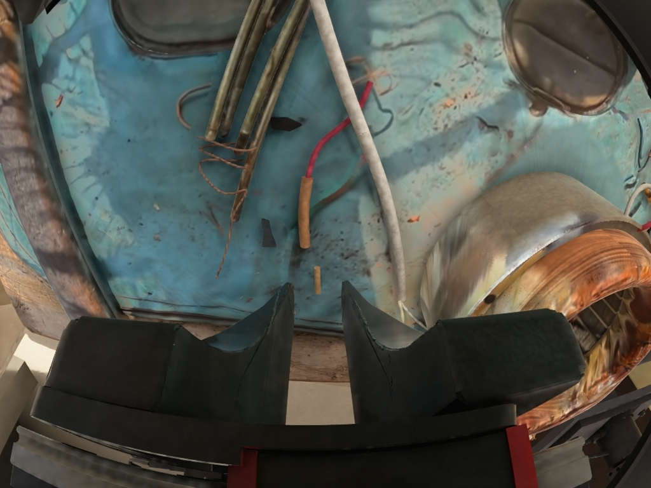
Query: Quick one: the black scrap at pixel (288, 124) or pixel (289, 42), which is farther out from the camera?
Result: the black scrap at pixel (288, 124)
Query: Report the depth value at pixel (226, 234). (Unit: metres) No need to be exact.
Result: ~0.15 metres
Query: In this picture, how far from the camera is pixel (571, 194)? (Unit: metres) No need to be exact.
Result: ~0.11 metres
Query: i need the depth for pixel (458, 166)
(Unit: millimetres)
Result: ~131 millimetres
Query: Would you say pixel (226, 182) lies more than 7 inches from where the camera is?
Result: no
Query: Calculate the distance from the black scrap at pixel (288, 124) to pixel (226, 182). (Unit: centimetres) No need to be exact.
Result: ~4 centimetres
